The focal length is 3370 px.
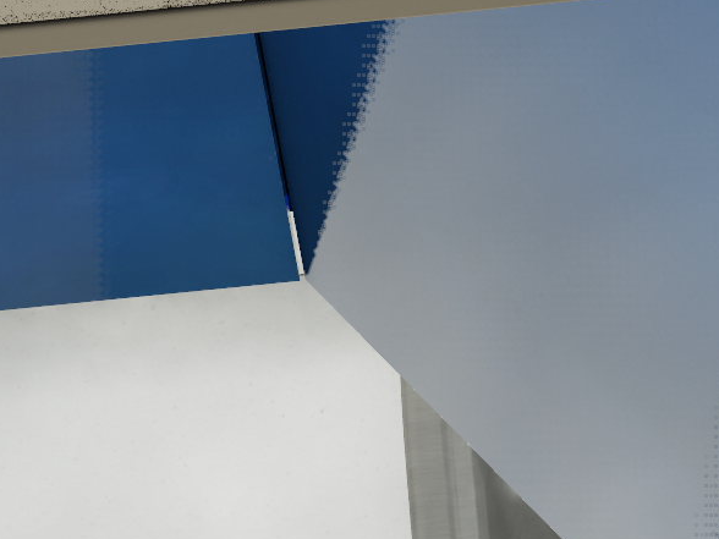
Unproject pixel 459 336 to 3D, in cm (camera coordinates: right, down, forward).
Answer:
(6.2, 4.2, 209.4)

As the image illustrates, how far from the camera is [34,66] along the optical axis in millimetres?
2068

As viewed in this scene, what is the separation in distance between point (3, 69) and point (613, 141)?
50.8cm

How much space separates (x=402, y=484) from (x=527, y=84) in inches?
44.86

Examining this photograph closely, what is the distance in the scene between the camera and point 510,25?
172.0 centimetres

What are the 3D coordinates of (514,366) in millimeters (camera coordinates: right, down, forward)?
(93, 58, 2041)

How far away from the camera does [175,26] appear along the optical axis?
93.4 centimetres

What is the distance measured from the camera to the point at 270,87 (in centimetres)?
210.2

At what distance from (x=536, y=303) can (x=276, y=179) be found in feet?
0.99

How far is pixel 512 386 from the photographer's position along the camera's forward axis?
206.7 centimetres

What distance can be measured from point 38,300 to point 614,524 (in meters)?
0.46

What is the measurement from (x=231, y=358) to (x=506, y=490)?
10.63 inches

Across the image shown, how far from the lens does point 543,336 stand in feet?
6.45

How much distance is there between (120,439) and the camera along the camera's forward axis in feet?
9.52

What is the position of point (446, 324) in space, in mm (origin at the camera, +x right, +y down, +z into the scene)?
(54, 34, 2099)

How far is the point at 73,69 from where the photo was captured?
207.3cm

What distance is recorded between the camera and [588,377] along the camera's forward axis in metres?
1.94

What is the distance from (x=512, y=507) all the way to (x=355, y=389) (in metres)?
0.18
